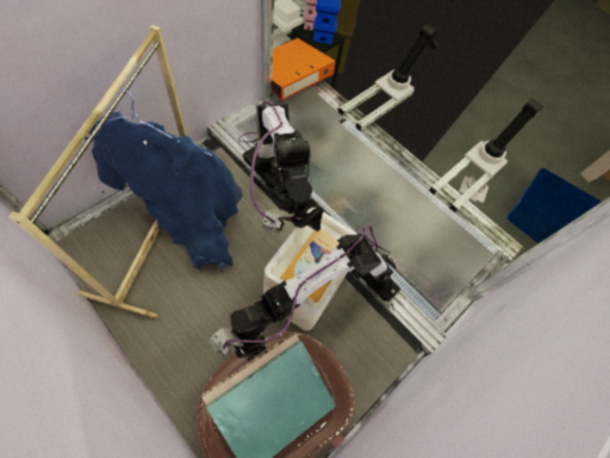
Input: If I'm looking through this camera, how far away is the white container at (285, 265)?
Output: 1.1 m
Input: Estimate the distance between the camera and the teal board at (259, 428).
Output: 1.1 m
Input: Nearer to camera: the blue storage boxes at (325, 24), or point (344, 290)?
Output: Point (344, 290)
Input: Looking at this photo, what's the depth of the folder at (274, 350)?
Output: 1.1 m
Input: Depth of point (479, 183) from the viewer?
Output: 1.6 m
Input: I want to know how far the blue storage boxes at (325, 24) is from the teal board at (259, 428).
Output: 1.7 m
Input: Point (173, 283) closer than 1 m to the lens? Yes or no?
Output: No
